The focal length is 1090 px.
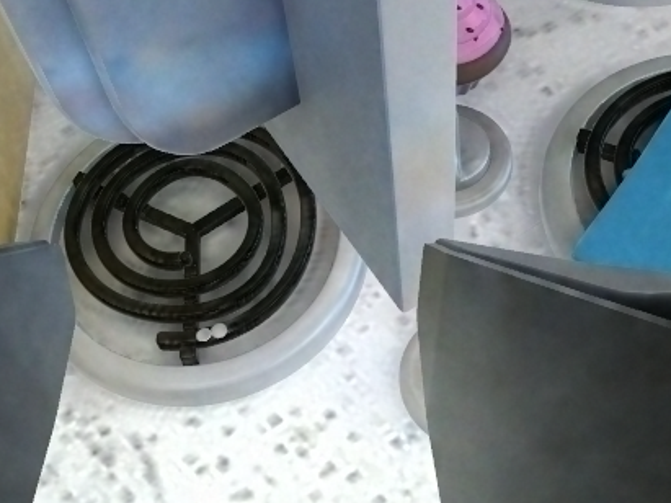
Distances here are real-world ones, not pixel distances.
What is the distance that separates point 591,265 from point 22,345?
52 millimetres

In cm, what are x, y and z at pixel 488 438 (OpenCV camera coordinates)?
(1.1, 1.4, 8.0)

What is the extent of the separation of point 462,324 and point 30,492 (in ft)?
0.15

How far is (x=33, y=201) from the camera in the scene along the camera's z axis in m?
0.46

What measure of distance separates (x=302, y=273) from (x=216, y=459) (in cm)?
7.5

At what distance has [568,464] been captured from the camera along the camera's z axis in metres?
0.06

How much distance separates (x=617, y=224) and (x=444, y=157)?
0.29 meters

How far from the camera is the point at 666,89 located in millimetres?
439

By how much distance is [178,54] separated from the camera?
118 millimetres

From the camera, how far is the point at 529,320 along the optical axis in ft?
0.22

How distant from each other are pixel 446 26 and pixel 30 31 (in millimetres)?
42

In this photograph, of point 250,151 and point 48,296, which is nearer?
point 48,296

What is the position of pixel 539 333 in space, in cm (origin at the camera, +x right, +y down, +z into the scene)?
(1.2, 0.5, 6.4)

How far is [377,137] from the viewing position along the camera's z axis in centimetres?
11.7

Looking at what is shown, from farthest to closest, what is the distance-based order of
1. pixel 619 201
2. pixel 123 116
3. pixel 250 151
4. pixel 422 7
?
pixel 250 151
pixel 619 201
pixel 123 116
pixel 422 7

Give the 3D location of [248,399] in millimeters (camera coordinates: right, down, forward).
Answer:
(-32, 54, 404)

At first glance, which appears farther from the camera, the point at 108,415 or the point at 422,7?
the point at 108,415

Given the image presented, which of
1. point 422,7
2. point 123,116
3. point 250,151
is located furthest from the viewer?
point 250,151

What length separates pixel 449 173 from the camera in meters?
0.13

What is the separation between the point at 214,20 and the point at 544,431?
0.07 metres

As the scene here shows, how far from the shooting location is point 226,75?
0.12 m

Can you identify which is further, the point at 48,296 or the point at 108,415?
the point at 108,415

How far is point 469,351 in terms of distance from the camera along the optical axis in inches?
3.39
